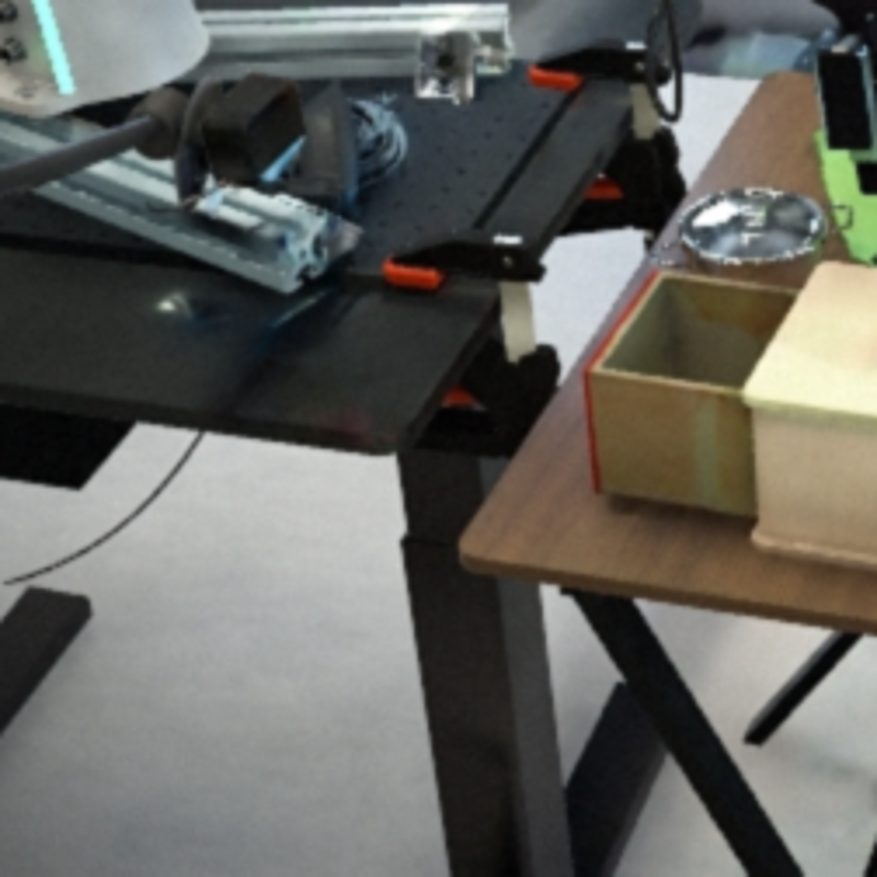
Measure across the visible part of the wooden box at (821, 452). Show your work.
Real span ≈ 18.0 cm
Endpoints: (807, 559), (847, 264)
Apparent span = √((847 - 807)² + (559 - 264)²) = 298 px
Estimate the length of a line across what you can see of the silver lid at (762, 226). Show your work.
Real span ≈ 9.9 cm
Endpoints: (679, 226), (827, 226)
Apparent span = 827 - 679 = 148 px
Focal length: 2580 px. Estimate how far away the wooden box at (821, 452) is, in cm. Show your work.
Distance from the camera = focal length · real span / apparent span = 2580 · 18.0 / 298 = 155.8 cm
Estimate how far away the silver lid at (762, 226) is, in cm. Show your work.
Distance from the camera = focal length · real span / apparent span = 2580 · 9.9 / 148 = 172.6 cm
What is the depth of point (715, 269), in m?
1.694
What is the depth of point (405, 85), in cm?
186.4
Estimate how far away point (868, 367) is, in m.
1.434
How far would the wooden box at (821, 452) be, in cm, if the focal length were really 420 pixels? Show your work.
Distance from the camera = focal length · real span / apparent span = 420 · 18.0 / 298 = 25.4 cm
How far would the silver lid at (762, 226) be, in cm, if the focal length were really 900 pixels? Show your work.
Distance from the camera = focal length · real span / apparent span = 900 · 9.9 / 148 = 60.2 cm
